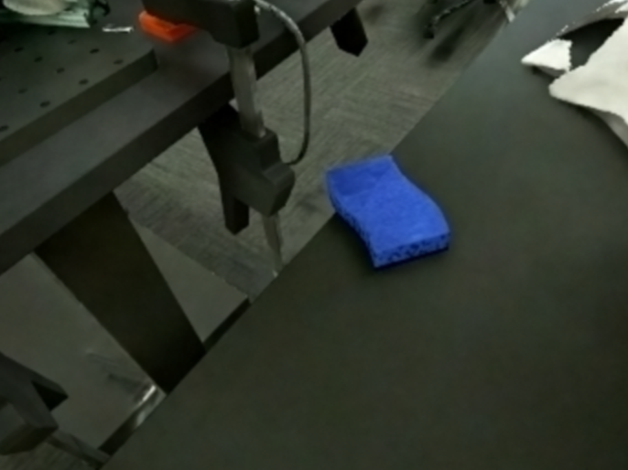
**Question:** Which object, the spot at pixel (x=482, y=262) or the spot at pixel (x=248, y=258), has more distance to the camera?
**Answer:** The spot at pixel (x=248, y=258)

**Question:** Is it the case that the spot at pixel (x=194, y=187) lies farther from the camera than the blue wavy slab at pixel (x=400, y=220)? Write 1 for yes and 0 for no.
**Answer:** 1

**Question:** Distance from camera: which is greater, the spot at pixel (x=11, y=167) or the spot at pixel (x=66, y=22)?
**Answer:** The spot at pixel (x=66, y=22)

